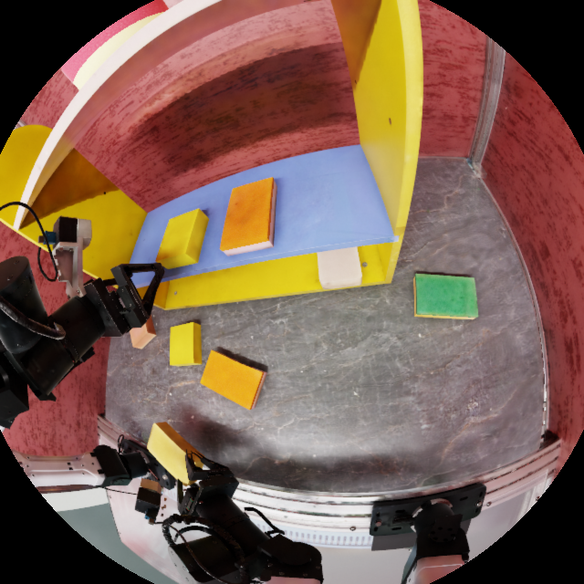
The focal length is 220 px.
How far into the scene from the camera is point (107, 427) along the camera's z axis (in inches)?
16.94

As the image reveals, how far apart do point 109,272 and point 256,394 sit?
0.37 meters

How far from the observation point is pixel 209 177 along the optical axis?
22.20 inches

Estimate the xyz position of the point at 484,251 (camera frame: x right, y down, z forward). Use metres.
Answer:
(0.379, -0.080, 0.316)

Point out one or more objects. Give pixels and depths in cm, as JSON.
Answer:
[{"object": "green cleaning sponge", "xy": [443, 290], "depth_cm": 30.4}, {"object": "dull yellow cleaning sponge", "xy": [166, 437], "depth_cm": 27.9}, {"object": "orange cleaning sponge", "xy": [253, 198], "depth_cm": 29.1}]

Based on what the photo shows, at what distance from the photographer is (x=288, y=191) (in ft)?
1.00

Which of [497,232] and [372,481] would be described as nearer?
[372,481]

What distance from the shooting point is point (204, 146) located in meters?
0.46

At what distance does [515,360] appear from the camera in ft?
0.77

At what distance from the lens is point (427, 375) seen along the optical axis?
0.29 m

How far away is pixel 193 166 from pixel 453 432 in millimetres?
835

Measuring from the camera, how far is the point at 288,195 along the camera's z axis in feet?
0.99

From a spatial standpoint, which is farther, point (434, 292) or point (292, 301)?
point (292, 301)

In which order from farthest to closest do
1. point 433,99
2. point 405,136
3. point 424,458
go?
point 433,99, point 424,458, point 405,136

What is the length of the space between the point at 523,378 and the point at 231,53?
801mm

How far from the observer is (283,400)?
0.34m

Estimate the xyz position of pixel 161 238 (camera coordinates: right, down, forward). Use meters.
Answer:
(-0.253, -0.103, 0.370)

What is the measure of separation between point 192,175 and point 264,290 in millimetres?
440
